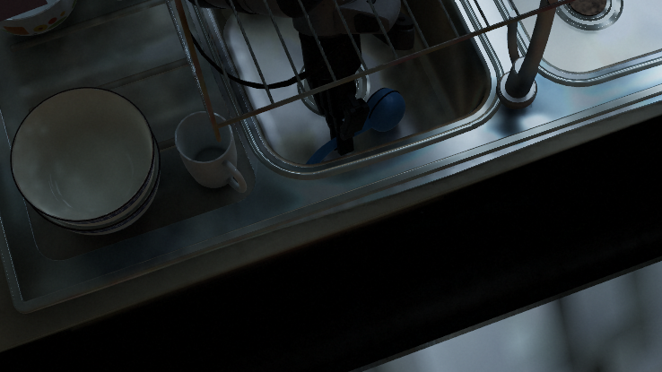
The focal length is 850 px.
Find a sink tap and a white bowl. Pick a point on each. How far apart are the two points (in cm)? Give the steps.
Sink tap: pixel (514, 82), depth ~ 98.5 cm
White bowl: pixel (85, 145), depth ~ 97.1 cm
Gap across the image ~ 49.9 cm
Depth gap = 98.5 - 97.1 = 1.4 cm
Total distance = sqrt(gap across the image**2 + depth gap**2) = sqrt(49.9**2 + 1.4**2) = 49.9 cm
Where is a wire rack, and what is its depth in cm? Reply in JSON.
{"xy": [204, 90], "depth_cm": 62.2}
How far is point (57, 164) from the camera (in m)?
0.963
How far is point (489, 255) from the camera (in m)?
1.396
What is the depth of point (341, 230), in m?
0.979
